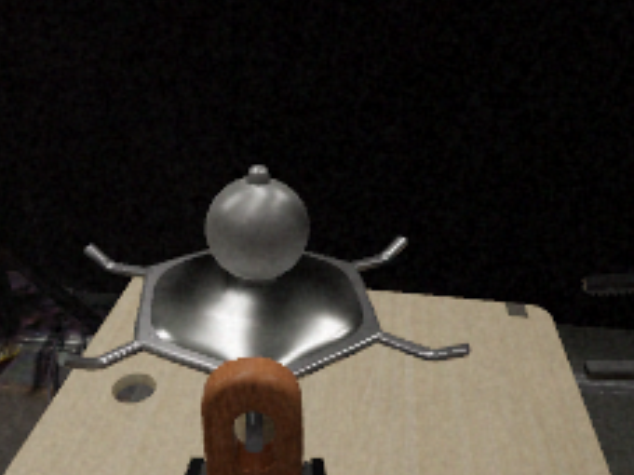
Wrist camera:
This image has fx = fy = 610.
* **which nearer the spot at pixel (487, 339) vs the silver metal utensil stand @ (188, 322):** The silver metal utensil stand @ (188, 322)
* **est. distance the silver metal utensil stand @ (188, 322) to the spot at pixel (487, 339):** 70 centimetres
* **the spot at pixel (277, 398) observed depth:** 14 centimetres
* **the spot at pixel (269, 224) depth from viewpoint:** 17 centimetres
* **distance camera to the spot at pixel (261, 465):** 15 centimetres
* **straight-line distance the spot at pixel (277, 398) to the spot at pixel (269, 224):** 5 centimetres
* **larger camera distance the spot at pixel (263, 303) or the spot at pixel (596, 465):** The spot at pixel (596, 465)
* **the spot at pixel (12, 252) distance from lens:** 170 centimetres
